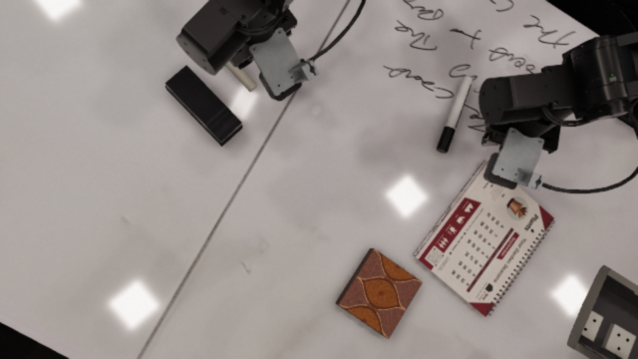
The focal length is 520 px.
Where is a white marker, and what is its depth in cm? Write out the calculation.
Location: (454, 119)
Endpoints: (441, 152), (468, 76)
Size in pixels = √((468 - 441)² + (152 - 76)²) = 81 px
True size ≈ 14.1 cm
Distance from the camera = focal length · true size / size in pixels = 520 · 14.1 / 81 = 90.5 cm
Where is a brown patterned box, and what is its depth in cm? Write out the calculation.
Location: (385, 299)
Endpoints: (361, 321), (397, 264)
Size in pixels = √((397 - 361)² + (321 - 264)²) = 67 px
True size ≈ 10.3 cm
Distance from the camera = focal length · true size / size in pixels = 520 · 10.3 / 67 = 79.9 cm
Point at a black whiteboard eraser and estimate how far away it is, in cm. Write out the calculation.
Location: (198, 101)
Endpoints: (174, 75), (233, 136)
Size in pixels = √((233 - 174)² + (136 - 75)²) = 85 px
True size ≈ 12.5 cm
Distance from the camera = focal length · true size / size in pixels = 520 · 12.5 / 85 = 76.5 cm
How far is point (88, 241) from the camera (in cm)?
75.4
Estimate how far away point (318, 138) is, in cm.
83.3
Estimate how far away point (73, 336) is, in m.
0.736
